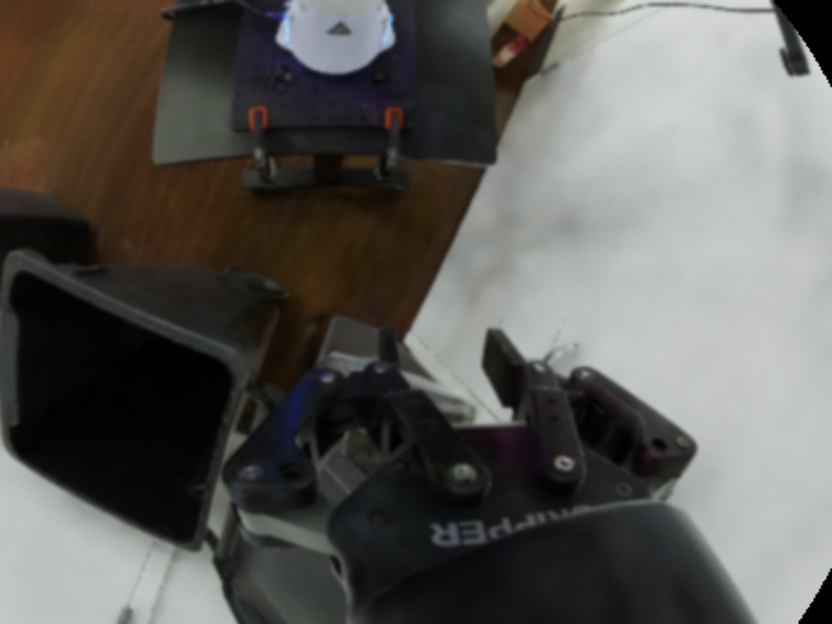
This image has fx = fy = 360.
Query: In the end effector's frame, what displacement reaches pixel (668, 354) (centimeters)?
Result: right by 37.6, then down by 10.7, then forward by 17.5
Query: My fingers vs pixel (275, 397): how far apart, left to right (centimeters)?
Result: left by 16.7
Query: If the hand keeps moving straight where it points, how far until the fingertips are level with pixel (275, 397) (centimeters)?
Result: 24.0
